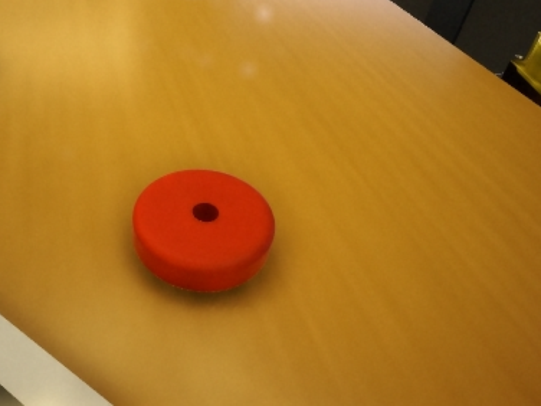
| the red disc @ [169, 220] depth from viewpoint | 5 inches |
